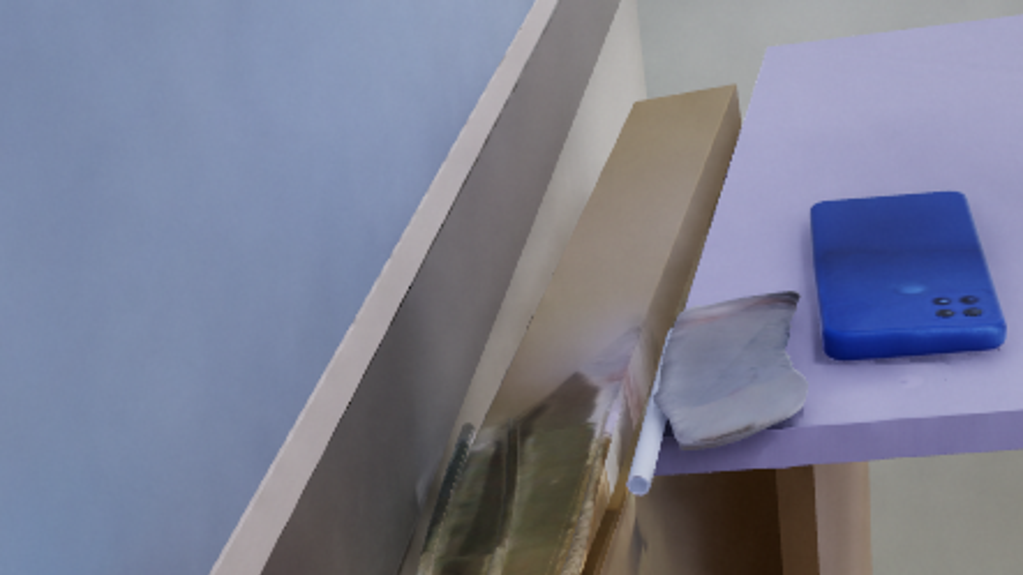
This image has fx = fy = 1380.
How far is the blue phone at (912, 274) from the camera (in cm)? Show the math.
Physical size ≈ 8.2 cm
Edge pixels: (815, 282), (990, 268)
Size in the image = √((990 - 815)² + (282 - 268)²) = 176 px
Depth = focal length × physical size / size in the image = 1380 × 8.2 / 176 = 64.3 cm
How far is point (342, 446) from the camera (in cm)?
48.6
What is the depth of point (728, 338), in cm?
62.8
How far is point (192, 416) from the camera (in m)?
0.374
